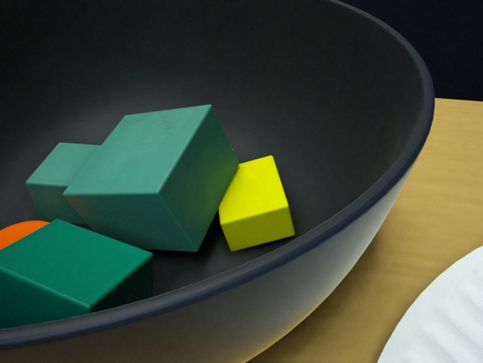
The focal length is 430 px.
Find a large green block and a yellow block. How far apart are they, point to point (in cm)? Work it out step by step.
Large green block: pixel (148, 165), depth ≈ 12.2 cm
Yellow block: pixel (248, 194), depth ≈ 13.9 cm
Offset across the image ≈ 3.0 cm
Depth offset = 13.9 - 12.2 = 1.7 cm
Total distance = sqrt(offset across the image^2 + depth offset^2) = sqrt(3.0^2 + 1.7^2) = 3.4 cm
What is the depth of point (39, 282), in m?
0.097
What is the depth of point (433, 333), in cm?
10.2
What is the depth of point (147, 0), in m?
0.183
